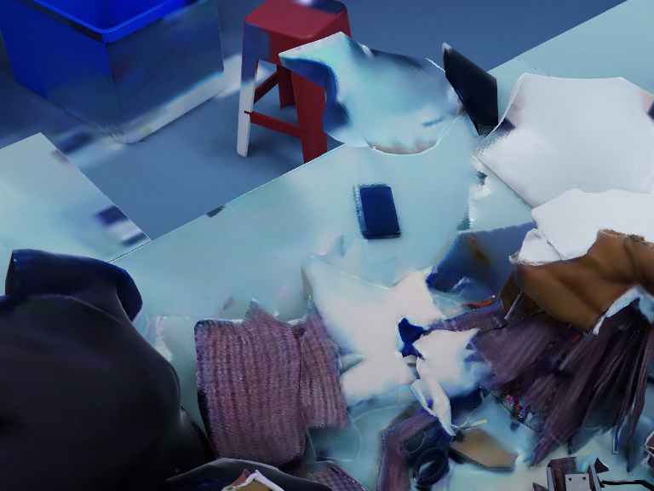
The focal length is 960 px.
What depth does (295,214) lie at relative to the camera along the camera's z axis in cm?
191.0

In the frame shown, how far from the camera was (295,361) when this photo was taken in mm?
1523

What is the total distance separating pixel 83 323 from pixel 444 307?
2.049ft

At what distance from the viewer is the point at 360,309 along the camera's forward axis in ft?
5.33

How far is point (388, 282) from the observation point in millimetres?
1715

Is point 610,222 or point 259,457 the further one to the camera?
point 610,222

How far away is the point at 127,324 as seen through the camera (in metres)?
1.51

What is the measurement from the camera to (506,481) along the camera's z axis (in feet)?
4.71

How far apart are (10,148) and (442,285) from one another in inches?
39.97

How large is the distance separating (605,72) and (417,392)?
111.2 cm

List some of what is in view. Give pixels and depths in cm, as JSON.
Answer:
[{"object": "pointed purple fabric", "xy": [581, 376], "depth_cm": 149.1}, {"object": "dark angular slab", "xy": [482, 91], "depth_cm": 218.2}, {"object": "dark blue phone", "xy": [378, 204], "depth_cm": 191.2}]

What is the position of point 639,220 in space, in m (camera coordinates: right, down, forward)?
(0.500, -0.040, 1.547)

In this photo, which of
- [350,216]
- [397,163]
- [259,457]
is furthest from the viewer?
[397,163]

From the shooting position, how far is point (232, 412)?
4.863 ft

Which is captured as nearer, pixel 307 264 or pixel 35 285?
pixel 35 285

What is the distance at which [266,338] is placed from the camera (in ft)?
5.14

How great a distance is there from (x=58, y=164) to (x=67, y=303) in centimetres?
63.4

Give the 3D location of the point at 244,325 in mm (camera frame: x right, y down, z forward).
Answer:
(-136, 132, 1602)
